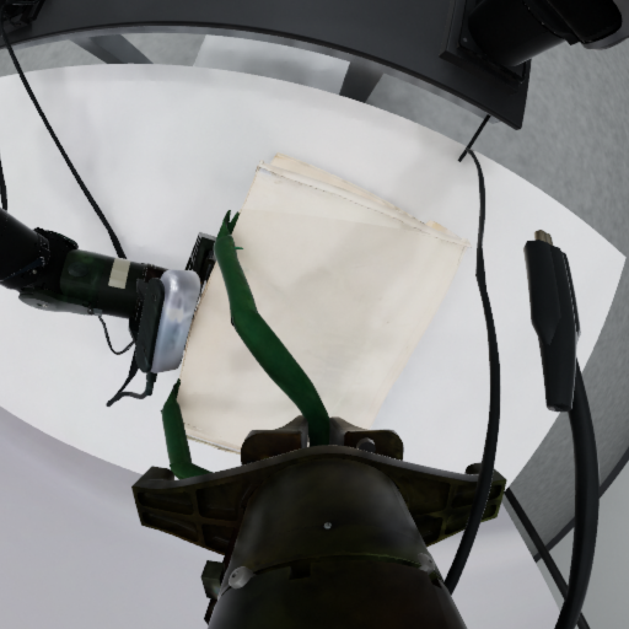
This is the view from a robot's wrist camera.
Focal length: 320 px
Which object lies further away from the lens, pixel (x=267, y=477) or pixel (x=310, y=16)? pixel (x=310, y=16)
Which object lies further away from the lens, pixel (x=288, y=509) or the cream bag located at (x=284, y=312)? the cream bag located at (x=284, y=312)
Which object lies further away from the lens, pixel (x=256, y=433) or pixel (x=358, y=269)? pixel (x=358, y=269)
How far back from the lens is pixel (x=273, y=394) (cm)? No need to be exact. approx. 30 centimeters
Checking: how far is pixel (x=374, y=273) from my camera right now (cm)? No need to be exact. approx. 29 centimeters
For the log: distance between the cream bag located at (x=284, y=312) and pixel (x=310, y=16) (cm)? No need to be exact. approx. 30 centimeters
